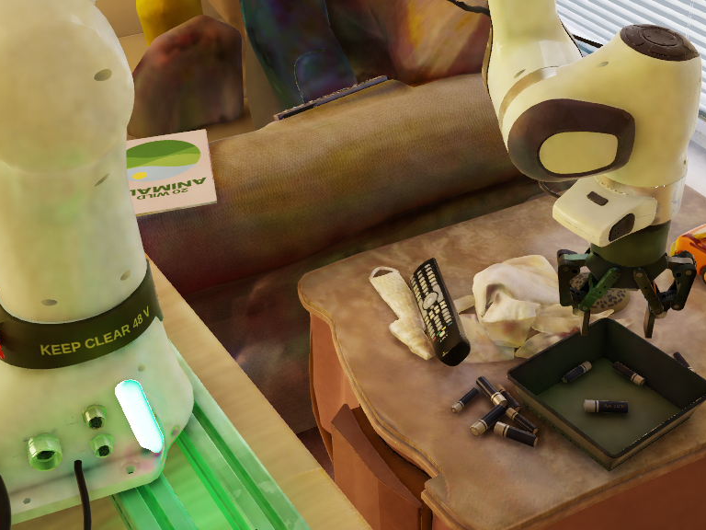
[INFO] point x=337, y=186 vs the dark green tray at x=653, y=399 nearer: The dark green tray at x=653, y=399
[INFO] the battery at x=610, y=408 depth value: 3.7 feet
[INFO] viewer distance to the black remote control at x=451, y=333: 3.9 feet
